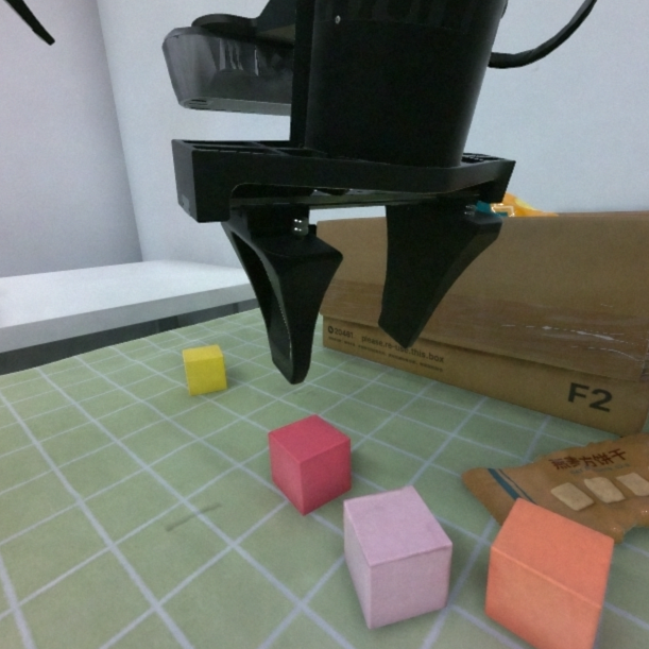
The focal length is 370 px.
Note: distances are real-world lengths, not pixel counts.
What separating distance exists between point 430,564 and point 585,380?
0.198 m

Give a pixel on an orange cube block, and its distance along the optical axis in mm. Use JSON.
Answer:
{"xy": [536, 560], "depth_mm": 135}

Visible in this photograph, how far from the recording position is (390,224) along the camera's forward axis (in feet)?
0.613

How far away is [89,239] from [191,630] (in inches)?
54.42

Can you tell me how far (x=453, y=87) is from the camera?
10.8 centimetres

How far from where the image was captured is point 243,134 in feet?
2.663

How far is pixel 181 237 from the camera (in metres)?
1.125

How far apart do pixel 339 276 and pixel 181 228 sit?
86.8cm

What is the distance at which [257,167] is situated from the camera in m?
0.104

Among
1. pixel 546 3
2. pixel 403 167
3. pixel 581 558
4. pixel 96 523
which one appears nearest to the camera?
pixel 403 167

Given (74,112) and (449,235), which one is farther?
(74,112)

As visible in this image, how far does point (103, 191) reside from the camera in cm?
125.3

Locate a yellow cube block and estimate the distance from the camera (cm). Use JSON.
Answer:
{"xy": [212, 371], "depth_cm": 34.5}

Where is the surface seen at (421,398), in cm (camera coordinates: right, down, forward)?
(8.4, 6.4, 32.5)

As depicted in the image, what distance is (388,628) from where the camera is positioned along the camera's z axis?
0.148 metres

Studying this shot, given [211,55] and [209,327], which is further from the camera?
[209,327]

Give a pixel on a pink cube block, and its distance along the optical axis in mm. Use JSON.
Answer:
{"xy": [385, 553], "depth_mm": 140}

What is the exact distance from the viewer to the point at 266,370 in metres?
0.396

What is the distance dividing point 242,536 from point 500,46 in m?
0.566

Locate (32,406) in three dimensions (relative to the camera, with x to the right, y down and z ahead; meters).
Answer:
(-0.262, 0.073, 0.336)

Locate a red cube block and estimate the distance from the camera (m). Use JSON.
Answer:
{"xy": [316, 472], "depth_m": 0.202}
